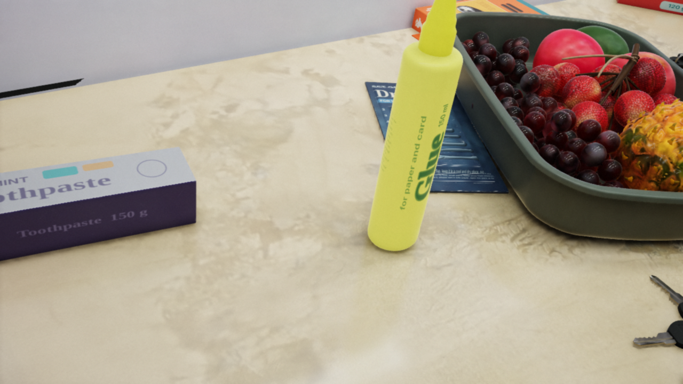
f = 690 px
Query: Determine whether the yellow glue bottle seen at (x=403, y=207) or the surface at (x=441, y=44) is closer to the camera.
[A] the yellow glue bottle seen at (x=403, y=207)
[B] the surface at (x=441, y=44)
Result: B
Query: Determine whether the surface at (x=122, y=288) or the surface at (x=256, y=146) is closer to the camera.
[A] the surface at (x=122, y=288)
[B] the surface at (x=256, y=146)
Result: A
Query: Determine whether the surface at (x=4, y=140) or the surface at (x=143, y=192) is closer to the camera.
[A] the surface at (x=4, y=140)
[B] the surface at (x=143, y=192)
Result: B
Query: From the camera, how far is the surface at (x=2, y=48)?
[A] 95.8cm
[B] 63.5cm
[C] 42.2cm
Result: B
Query: Depth to the surface at (x=618, y=220), please.
[A] 57.8cm
[B] 29.0cm
[C] 115.1cm
[D] 229.4cm
Result: A
Query: What is the Euclidean distance between the yellow glue bottle seen at (x=403, y=207) and the surface at (x=256, y=146)?
[A] 185.1cm
[B] 18.7cm
[C] 40.1cm
[D] 86.2cm
Result: B
